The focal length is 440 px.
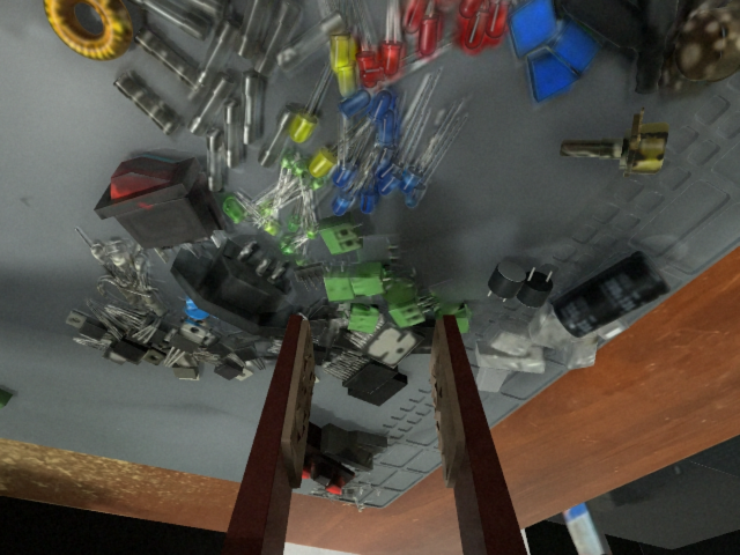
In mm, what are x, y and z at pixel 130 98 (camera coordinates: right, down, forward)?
(-69, -51, 126)

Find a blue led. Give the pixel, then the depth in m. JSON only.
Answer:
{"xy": [342, 204], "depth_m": 0.149}

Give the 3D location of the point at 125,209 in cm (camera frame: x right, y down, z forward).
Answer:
(-7.8, -2.1, 13.9)

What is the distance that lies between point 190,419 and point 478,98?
0.753 ft

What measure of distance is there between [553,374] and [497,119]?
0.476 feet

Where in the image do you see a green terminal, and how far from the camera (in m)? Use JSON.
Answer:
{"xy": [335, 231], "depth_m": 0.154}

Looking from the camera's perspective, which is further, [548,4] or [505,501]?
[548,4]

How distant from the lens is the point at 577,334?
17.5 cm

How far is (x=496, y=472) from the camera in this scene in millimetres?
90

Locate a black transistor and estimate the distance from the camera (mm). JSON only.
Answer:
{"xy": [249, 352], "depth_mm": 204}

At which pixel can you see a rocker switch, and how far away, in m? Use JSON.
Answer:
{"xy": [172, 206], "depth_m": 0.141}

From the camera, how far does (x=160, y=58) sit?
0.389 ft

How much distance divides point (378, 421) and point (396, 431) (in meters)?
0.016

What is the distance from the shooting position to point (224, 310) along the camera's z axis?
0.161m

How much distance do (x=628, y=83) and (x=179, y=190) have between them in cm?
13.6

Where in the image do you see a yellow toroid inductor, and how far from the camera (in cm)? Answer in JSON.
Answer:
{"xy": [90, 43], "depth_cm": 11.4}

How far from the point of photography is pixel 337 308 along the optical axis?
0.184 metres

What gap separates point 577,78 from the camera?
12.0 cm

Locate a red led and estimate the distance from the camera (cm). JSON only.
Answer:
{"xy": [389, 54], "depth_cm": 11.7}

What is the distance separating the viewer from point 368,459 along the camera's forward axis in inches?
10.35

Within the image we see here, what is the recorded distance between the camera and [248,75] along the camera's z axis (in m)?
0.122

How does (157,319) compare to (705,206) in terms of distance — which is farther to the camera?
(157,319)

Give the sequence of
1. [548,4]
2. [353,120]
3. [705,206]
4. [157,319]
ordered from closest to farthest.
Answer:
[548,4] < [353,120] < [705,206] < [157,319]
